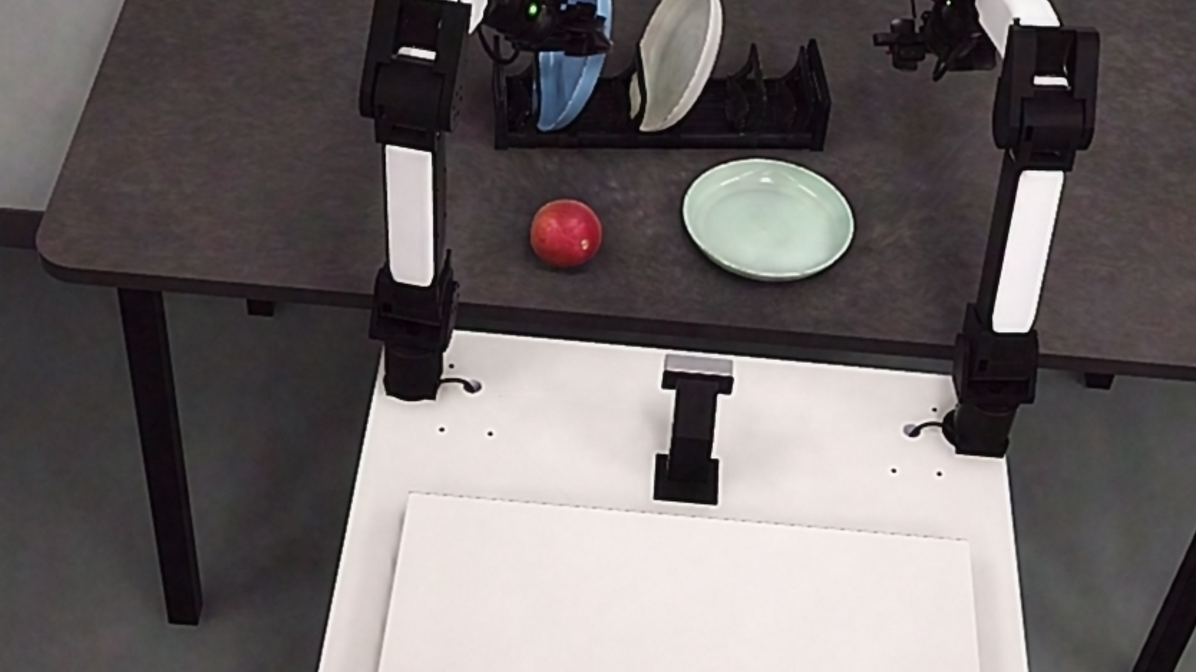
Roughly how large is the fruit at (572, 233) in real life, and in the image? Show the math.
Real span ~ 7.7 cm
Opposite edges: (530, 233), (600, 233)
Span in the image = 600 - 530 = 70 px
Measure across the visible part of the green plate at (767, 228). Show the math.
Real span ~ 19.7 cm
Opposite edges: (684, 219), (853, 219)
Span in the image = 853 - 684 = 169 px
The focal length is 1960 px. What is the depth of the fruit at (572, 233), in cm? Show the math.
Depth = focal length * real span / span in the image = 1960 * 7.7 / 70 = 215.6 cm
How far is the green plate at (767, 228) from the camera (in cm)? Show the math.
Depth = focal length * real span / span in the image = 1960 * 19.7 / 169 = 228.5 cm
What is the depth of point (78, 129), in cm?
226.9
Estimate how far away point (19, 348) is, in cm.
301.7
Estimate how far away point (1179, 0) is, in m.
2.708
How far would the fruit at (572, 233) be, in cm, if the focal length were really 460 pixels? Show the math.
Depth = focal length * real span / span in the image = 460 * 7.7 / 70 = 50.6 cm
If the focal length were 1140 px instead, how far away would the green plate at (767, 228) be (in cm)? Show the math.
Depth = focal length * real span / span in the image = 1140 * 19.7 / 169 = 132.9 cm
